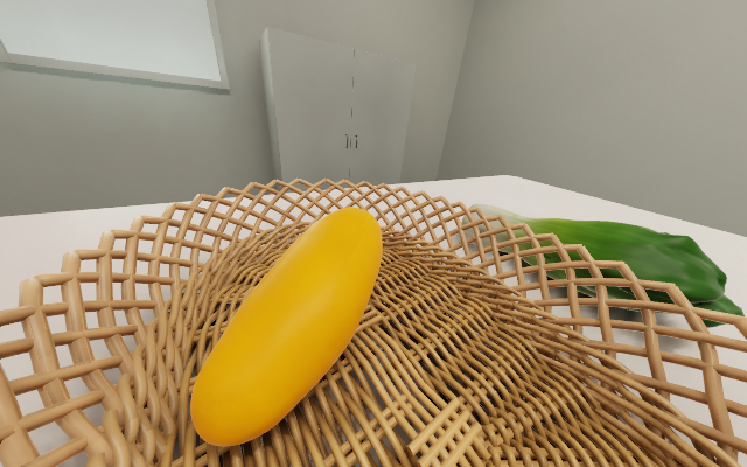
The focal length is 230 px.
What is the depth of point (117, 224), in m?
0.221
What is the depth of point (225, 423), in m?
0.065
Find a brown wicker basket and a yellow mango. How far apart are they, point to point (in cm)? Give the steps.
Brown wicker basket: at (140, 412), depth ≈ 7.7 cm
Yellow mango: at (315, 308), depth ≈ 8.4 cm
Difference across the image ≈ 6.7 cm
Depth difference = 8.4 − 7.7 = 0.7 cm
Straight-line distance = √(difference across the image² + depth difference²) = √(6.7² + 0.7²) = 6.7 cm
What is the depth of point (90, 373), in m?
0.073
